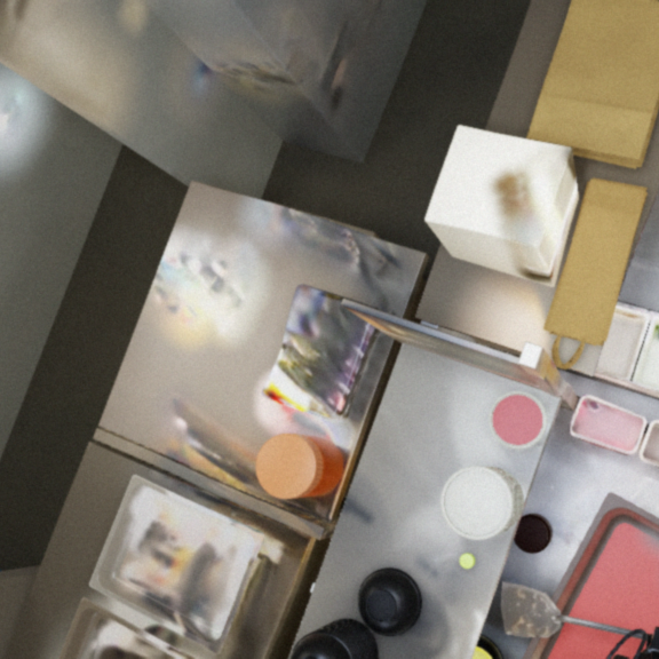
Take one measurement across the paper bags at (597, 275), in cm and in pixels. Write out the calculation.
Physical span ≈ 10.4 cm
Edges: (564, 266), (622, 283)
Span in the image = √((622 - 564)² + (283 - 266)²) = 60 px
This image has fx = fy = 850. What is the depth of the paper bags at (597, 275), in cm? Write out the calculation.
Distance = focal length · physical span / span in the image = 850 · 10.4 / 60 = 147.3 cm
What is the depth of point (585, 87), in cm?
152.0
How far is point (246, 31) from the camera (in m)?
2.221
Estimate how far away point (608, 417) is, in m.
1.781
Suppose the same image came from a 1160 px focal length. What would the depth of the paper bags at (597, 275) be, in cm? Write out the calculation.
Distance = focal length · physical span / span in the image = 1160 · 10.4 / 60 = 201.1 cm
